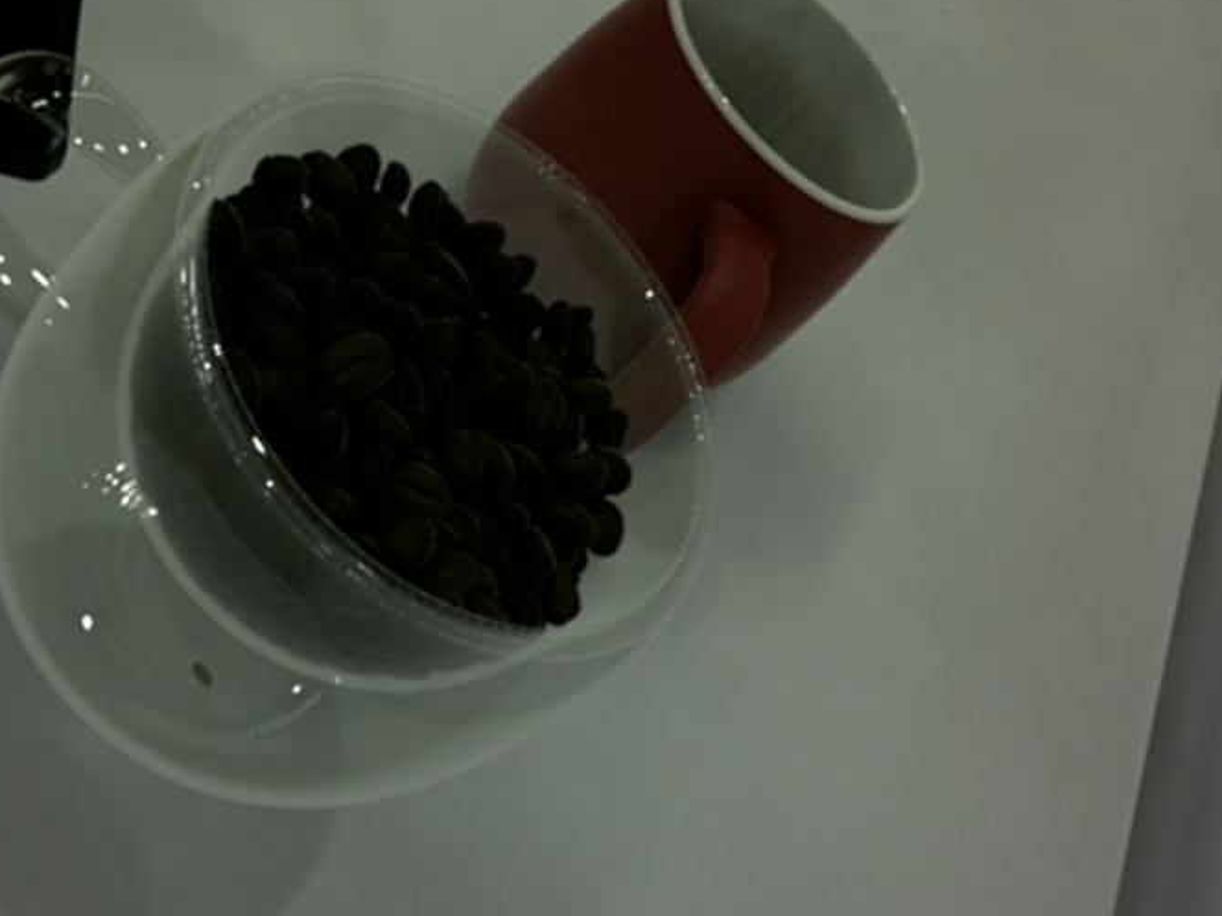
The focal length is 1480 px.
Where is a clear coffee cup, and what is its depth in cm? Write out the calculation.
Location: (214, 692)
Edges: (278, 85), (408, 792)
Apparent size = √((408 − 278)² + (792 − 85)²) = 719 px
Actual size ≈ 9.5 cm
Distance = focal length × actual size / apparent size = 1480 × 9.5 / 719 = 19.6 cm
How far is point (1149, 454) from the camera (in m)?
0.56
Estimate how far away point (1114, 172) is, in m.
0.70
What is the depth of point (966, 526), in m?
0.46
